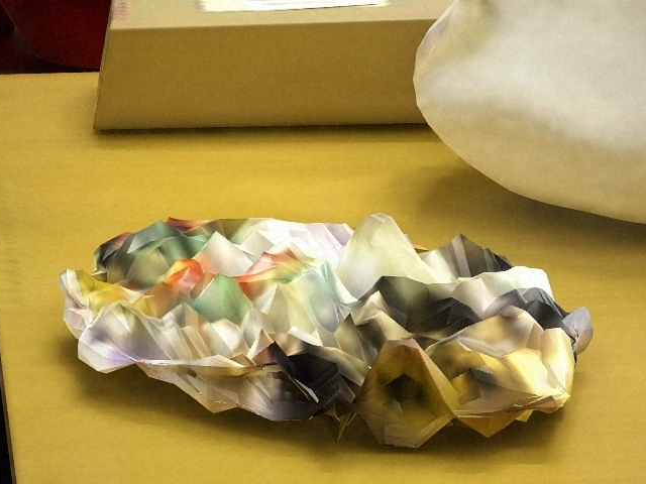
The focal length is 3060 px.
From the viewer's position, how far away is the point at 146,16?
1131 millimetres

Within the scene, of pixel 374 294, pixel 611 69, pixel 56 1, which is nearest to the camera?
pixel 374 294

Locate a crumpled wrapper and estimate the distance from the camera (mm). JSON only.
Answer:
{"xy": [353, 344], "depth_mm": 809}

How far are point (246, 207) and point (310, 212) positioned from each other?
2.2 cm

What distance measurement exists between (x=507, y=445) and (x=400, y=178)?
0.956 ft

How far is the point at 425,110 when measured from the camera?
100.1 cm

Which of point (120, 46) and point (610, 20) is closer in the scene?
point (610, 20)

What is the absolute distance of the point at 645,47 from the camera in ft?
3.114

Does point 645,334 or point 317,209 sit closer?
point 645,334

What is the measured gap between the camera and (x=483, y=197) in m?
1.036

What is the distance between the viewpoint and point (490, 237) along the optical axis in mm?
983

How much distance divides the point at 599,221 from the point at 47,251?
182mm

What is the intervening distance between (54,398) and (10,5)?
1.907 ft

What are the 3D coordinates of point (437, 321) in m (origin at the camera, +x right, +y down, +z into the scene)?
(0.031, 0.021, 0.823)

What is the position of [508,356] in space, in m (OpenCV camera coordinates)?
(0.048, 0.030, 0.790)

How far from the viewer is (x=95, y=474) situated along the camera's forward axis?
0.758 metres

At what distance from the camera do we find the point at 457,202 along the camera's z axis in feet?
3.375

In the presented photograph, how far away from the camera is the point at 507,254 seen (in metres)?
0.963
